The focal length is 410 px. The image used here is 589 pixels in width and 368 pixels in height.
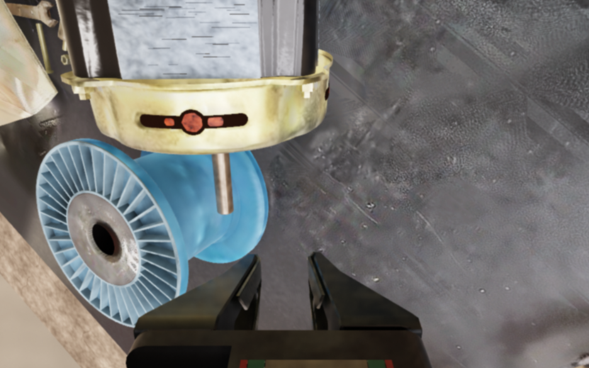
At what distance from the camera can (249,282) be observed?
13.6 cm

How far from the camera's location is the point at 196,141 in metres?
0.17

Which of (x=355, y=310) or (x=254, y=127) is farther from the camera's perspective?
(x=254, y=127)

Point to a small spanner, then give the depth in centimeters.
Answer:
(45, 17), 34.6 centimeters

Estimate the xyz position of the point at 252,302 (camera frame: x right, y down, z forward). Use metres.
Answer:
(-0.017, 0.048, 0.166)

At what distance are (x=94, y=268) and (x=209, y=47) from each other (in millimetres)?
182

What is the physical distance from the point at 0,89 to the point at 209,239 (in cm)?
25.2

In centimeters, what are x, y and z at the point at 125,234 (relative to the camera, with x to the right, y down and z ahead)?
(-9.8, 2.9, 23.9)

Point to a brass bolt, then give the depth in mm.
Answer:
[46, 56], 363 mm

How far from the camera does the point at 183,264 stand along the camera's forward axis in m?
0.23

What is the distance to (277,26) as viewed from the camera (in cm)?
15.6

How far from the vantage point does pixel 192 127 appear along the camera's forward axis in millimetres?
162

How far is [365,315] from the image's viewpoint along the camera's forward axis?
0.344ft

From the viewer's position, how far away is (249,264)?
0.517 ft

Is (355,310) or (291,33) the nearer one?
(355,310)

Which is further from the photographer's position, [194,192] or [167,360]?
[194,192]

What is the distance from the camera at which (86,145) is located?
22.9cm

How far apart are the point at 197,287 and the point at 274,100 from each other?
0.264 ft

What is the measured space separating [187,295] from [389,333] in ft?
0.19
